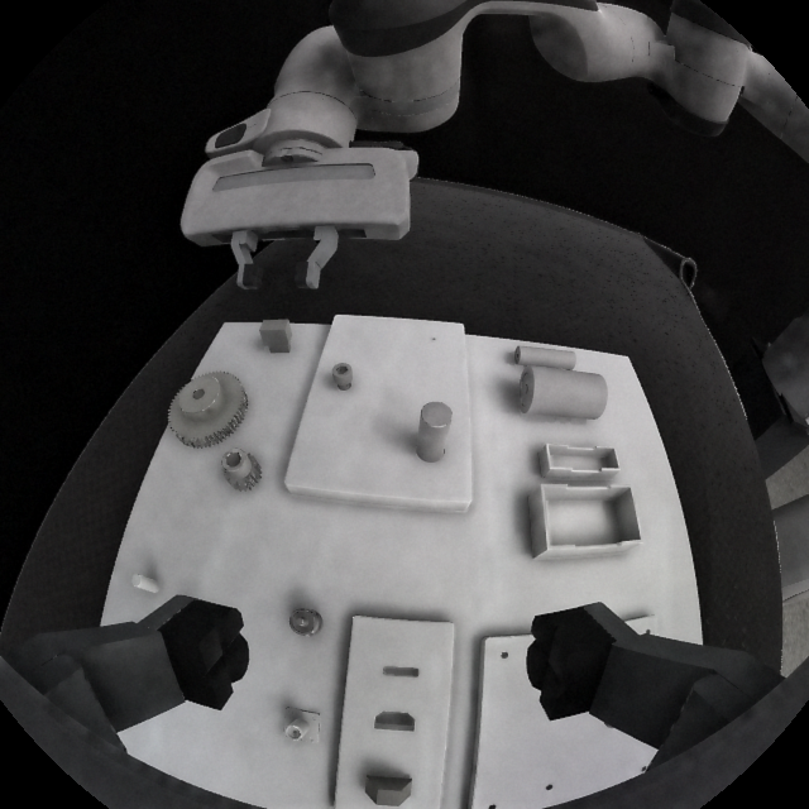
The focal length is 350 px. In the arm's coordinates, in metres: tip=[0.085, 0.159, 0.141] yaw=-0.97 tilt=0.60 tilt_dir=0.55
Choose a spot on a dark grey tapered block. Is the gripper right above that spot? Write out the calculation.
Dark grey tapered block: at (401, 786)
Where the gripper would land: (388, 636)
Offset right in the image ≈ 0.006 m
Offset up in the image ≈ -0.078 m
Image right, in the arm's axes = (cos(yaw), sin(yaw)) = (cos(-0.97), sin(-0.97)) = (0.565, -0.825)
Image up, in the arm's axes = (-sin(yaw), cos(yaw)) = (0.825, 0.565)
Move = offset right * image right + offset up * image up = 0.006 * (0.565, -0.825) + (-0.078) * (0.825, 0.565) = (-0.061, -0.049) m
Goal = tip + move = (0.085, 0.159) + (-0.061, -0.049) = (0.024, 0.110) m
Length of the move = sqrt((-0.061)^2 + (-0.049)^2) = 0.078 m
Lined up (within 0.02 m)? 0.078 >= 0.02, so no
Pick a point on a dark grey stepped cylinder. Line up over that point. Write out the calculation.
Dark grey stepped cylinder: at (301, 623)
Where the gripper would land: (388, 636)
Offset right in the image ≈ -0.039 m
Offset up in the image ≈ 0.003 m
Image right, in the arm's axes = (cos(yaw), sin(yaw)) = (cos(-0.97), sin(-0.97)) = (0.565, -0.825)
Image up, in the arm's axes = (-sin(yaw), cos(yaw)) = (0.825, 0.565)
Move = offset right * image right + offset up * image up = -0.039 * (0.565, -0.825) + 0.003 * (0.825, 0.565) = (-0.020, 0.034) m
Goal = tip + move = (0.085, 0.159) + (-0.020, 0.034) = (0.065, 0.193) m
Length of the move = sqrt((-0.020)^2 + 0.034^2) = 0.039 m
Lined up before moving (within 0.02 m)? 0.039 >= 0.02, so no
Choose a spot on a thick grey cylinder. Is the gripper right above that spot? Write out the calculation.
Thick grey cylinder: at (541, 393)
Where the gripper would land: (388, 636)
Offset right in the image ≈ 0.095 m
Offset up in the image ≈ 0.136 m
Image right, in the arm's axes = (cos(yaw), sin(yaw)) = (cos(-0.97), sin(-0.97)) = (0.565, -0.825)
Image up, in the arm's axes = (-sin(yaw), cos(yaw)) = (0.825, 0.565)
Move = offset right * image right + offset up * image up = 0.095 * (0.565, -0.825) + 0.136 * (0.825, 0.565) = (0.166, -0.002) m
Goal = tip + move = (0.085, 0.159) + (0.166, -0.002) = (0.251, 0.157) m
Length of the move = sqrt(0.166^2 + (-0.002)^2) = 0.166 m
Lined up (within 0.02 m)? 0.166 >= 0.02, so no
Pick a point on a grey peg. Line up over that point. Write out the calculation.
Grey peg: at (427, 432)
Where the gripper would land: (388, 636)
Offset right in the image ≈ 0.018 m
Offset up in the image ≈ 0.097 m
Image right, in the arm's axes = (cos(yaw), sin(yaw)) = (cos(-0.97), sin(-0.97)) = (0.565, -0.825)
Image up, in the arm's axes = (-sin(yaw), cos(yaw)) = (0.825, 0.565)
Move = offset right * image right + offset up * image up = 0.018 * (0.565, -0.825) + 0.097 * (0.825, 0.565) = (0.090, 0.040) m
Goal = tip + move = (0.085, 0.159) + (0.090, 0.040) = (0.175, 0.199) m
Length of the move = sqrt(0.090^2 + 0.040^2) = 0.098 m
Lined up before moving (within 0.02 m)? 0.098 >= 0.02, so no
